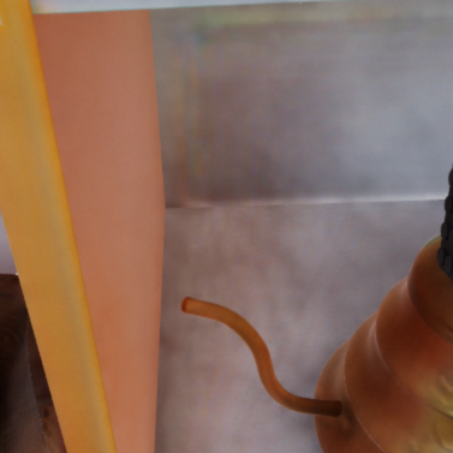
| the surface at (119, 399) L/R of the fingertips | left |
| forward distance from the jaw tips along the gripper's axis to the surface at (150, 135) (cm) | 28.4 |
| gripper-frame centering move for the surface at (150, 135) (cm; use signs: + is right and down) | (-2.2, 4.5) |
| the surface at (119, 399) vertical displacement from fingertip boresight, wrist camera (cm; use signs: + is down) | 10.0 |
